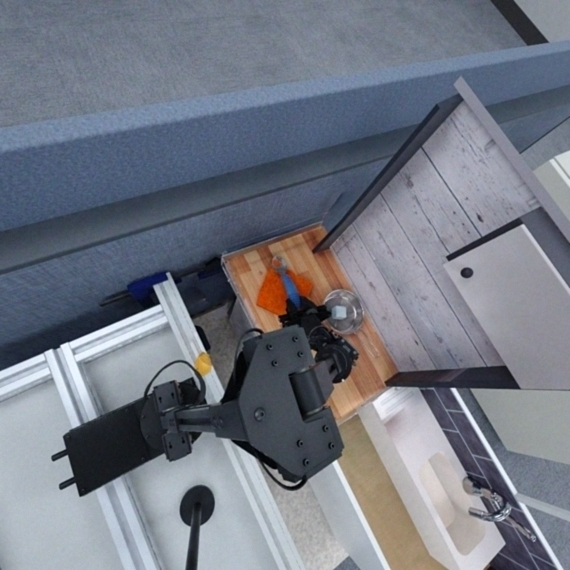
From the viewpoint of this photo, the spoon at (296, 300) is 0.60 m away.
The distance from the camera to the silver metal pan at (356, 314) comes out to 0.67 m.
The estimated depth of the surface at (57, 340) from the camera is 0.68 m.
Relative to the camera, the surface at (312, 194) sits at a depth of 0.61 m.
The surface at (244, 185) is at a depth of 0.49 m.
From where the picture was taken, the surface at (516, 427) is about 1.11 m away.
The actual distance between the spoon at (296, 300) and the silver metal pan at (356, 314) is close to 0.16 m.
The distance from the camera to the surface at (375, 160) comes out to 0.59 m.
